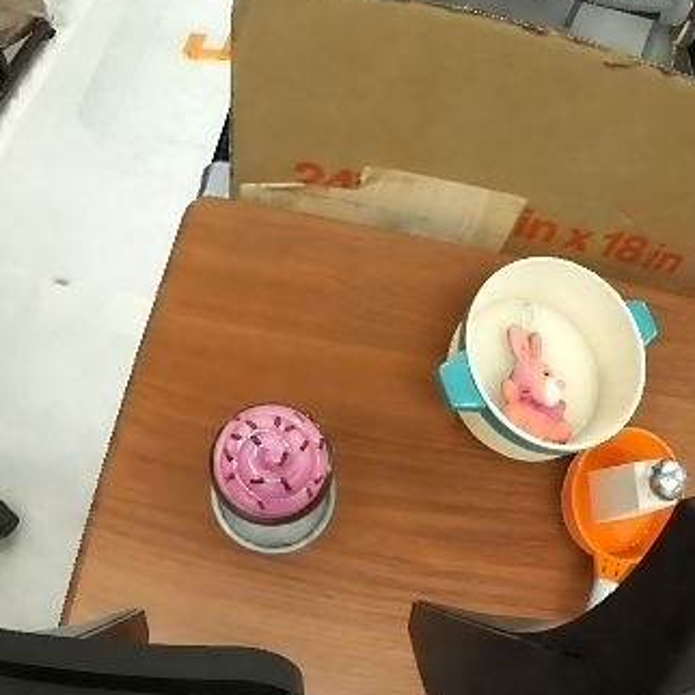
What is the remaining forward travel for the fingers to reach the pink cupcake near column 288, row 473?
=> Approx. 7.1 centimetres
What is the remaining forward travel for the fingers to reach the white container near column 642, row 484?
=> Approx. 13.0 centimetres
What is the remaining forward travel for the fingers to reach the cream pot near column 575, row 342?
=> Approx. 25.3 centimetres
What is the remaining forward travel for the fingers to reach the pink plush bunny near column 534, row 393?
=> Approx. 20.1 centimetres
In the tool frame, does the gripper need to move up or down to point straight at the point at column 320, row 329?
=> Down
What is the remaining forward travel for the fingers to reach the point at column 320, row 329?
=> Approx. 26.7 centimetres
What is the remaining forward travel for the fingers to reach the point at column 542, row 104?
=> Approx. 26.6 centimetres
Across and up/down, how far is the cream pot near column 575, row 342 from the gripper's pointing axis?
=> Right 22.1 centimetres / down 3.8 centimetres
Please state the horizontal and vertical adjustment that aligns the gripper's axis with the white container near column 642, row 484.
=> Right 21.6 centimetres / down 7.6 centimetres
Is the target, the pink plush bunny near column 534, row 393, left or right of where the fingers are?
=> Right
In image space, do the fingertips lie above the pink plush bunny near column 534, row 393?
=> No
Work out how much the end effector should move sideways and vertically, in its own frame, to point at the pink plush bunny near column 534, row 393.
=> Right 16.6 centimetres / down 4.8 centimetres
